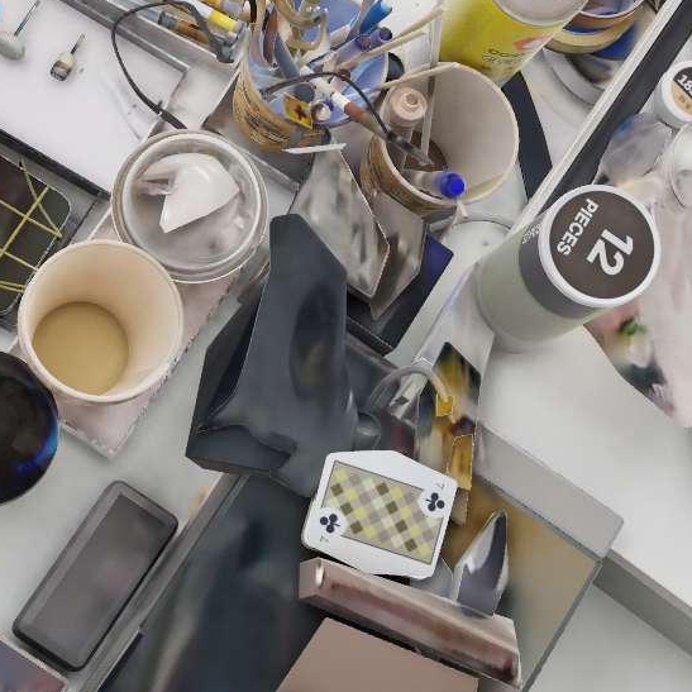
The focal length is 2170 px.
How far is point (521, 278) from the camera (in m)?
1.162
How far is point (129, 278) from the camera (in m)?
1.231
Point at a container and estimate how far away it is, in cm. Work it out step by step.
Pixel: (153, 201)
Endpoints: (130, 153), (251, 254)
Size in the image = sqrt((251 - 130)^2 + (254 - 153)^2) = 158 px
Physical size: about 8.9 cm
Depth = focal length * physical size / size in the image = 2170 * 8.9 / 158 = 122.2 cm
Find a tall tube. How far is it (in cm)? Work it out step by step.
Pixel: (543, 290)
Endpoints: (537, 216), (591, 319)
Size in the image = sqrt((591 - 537)^2 + (319 - 216)^2) = 116 px
Physical size: about 6.4 cm
Depth = focal length * physical size / size in the image = 2170 * 6.4 / 116 = 119.7 cm
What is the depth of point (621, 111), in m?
1.324
